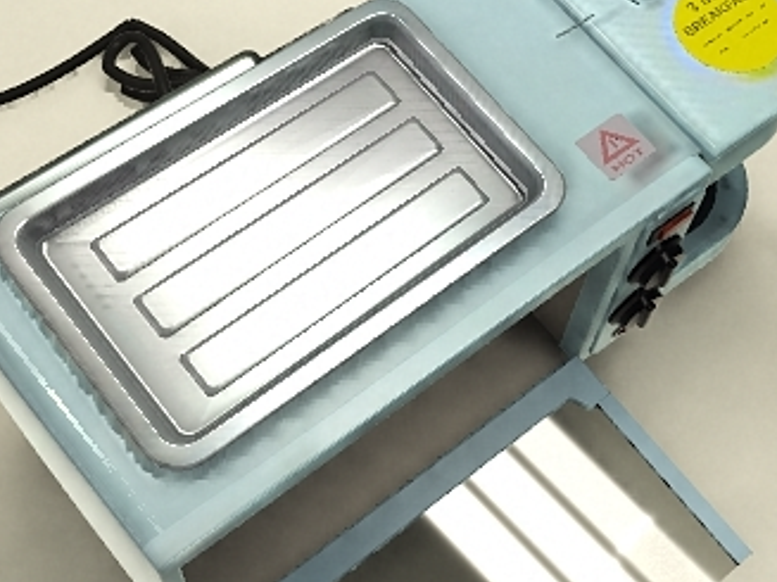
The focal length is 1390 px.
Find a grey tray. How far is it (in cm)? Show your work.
Position in the image: (203, 207)
Endpoints: (74, 360), (472, 74)
Size in the image = sqrt((472 - 74)^2 + (360 - 74)^2) = 490 px
Actual size ≈ 22.5 cm
Distance = focal length * actual size / size in the image = 1390 * 22.5 / 490 = 63.8 cm
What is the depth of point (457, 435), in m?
0.763
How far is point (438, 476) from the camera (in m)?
0.736
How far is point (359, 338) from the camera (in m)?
0.596
